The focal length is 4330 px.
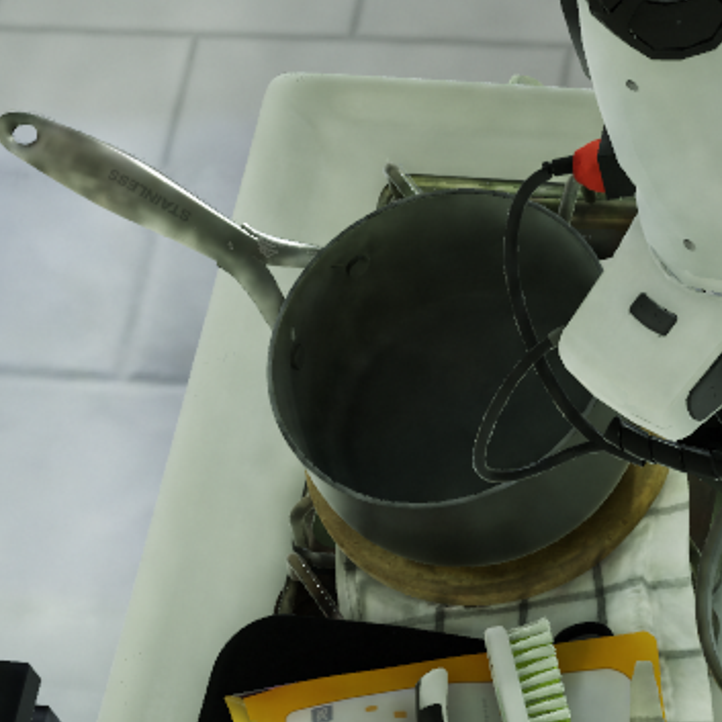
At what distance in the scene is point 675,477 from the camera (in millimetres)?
2024

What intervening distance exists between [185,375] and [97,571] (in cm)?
16.8

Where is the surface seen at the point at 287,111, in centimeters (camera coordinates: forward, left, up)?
(221.4, 3.7, 12.7)

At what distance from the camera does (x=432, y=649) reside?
6.575 ft

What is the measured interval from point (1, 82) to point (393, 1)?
0.321 metres

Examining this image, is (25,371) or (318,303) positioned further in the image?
(25,371)

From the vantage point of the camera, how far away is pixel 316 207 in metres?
2.195

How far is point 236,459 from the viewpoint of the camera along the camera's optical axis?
2133mm

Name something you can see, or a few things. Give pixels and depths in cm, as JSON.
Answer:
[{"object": "grey saucepan", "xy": [369, 361], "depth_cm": 207.9}]

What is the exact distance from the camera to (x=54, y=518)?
3.227 m

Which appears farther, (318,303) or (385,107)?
(385,107)

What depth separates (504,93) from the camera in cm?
218.4

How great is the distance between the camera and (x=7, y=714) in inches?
90.46

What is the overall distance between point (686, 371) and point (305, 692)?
16.79 inches

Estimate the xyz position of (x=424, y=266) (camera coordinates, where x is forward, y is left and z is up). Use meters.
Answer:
(2.070, -0.030, 0.045)

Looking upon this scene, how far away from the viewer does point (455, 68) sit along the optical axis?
3.323 m

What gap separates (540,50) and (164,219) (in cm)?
130.9

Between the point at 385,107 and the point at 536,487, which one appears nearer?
the point at 536,487
